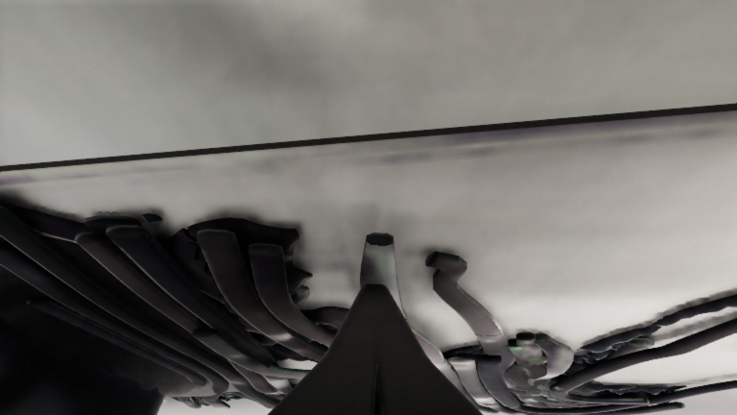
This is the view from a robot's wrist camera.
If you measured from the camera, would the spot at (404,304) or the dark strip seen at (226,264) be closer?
the dark strip seen at (226,264)
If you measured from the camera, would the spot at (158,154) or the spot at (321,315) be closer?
the spot at (158,154)
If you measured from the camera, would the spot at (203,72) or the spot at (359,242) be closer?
the spot at (203,72)
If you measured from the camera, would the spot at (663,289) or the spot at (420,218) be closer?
the spot at (420,218)
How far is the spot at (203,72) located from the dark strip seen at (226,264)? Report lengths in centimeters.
about 4.6 cm
